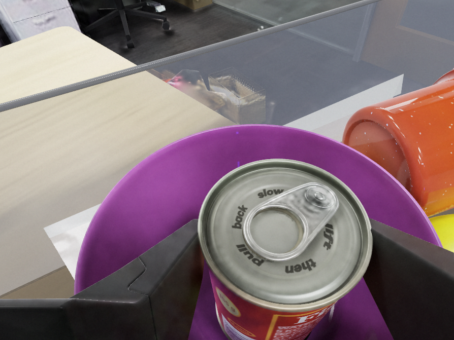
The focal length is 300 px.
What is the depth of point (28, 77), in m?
0.365
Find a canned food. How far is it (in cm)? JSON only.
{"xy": [251, 217], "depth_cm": 9.8}
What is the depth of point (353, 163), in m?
0.167
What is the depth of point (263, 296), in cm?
8.4
